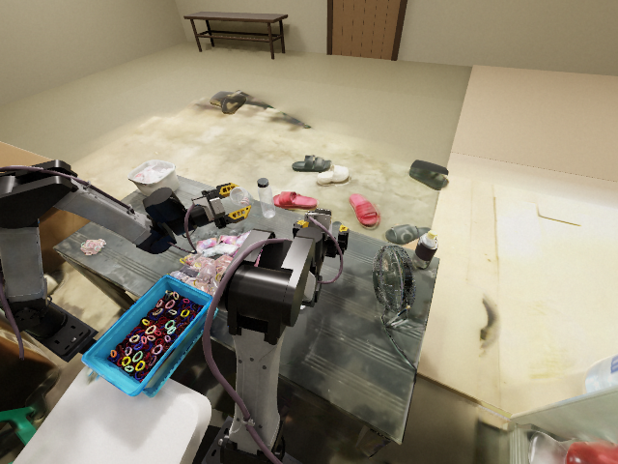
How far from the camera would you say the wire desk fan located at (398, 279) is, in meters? 0.617
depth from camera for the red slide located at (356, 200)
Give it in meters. 1.582
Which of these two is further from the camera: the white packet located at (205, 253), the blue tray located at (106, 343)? white packet
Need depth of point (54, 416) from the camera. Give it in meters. 0.566
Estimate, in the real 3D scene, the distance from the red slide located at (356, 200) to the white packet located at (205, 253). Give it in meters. 1.007
